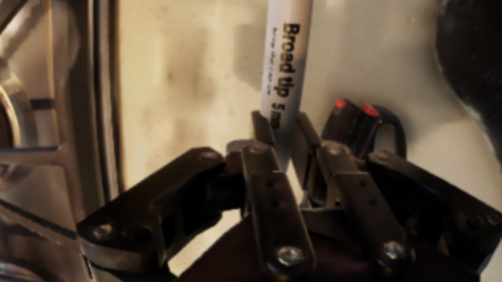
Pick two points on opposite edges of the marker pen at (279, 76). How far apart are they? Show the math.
Real size ≈ 1.8 cm
Opposite edges: (263, 75), (304, 79)
Size in the image = √((304 − 263)² + (79 − 75)²) = 41 px
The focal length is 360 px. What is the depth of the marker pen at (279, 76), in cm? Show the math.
Distance from the camera = focal length × real size / size in the image = 360 × 1.8 / 41 = 15.8 cm
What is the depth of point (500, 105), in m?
0.179
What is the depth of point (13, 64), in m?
0.232
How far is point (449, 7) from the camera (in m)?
0.170
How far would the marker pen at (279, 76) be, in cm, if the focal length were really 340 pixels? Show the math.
Distance from the camera = focal length × real size / size in the image = 340 × 1.8 / 41 = 14.9 cm
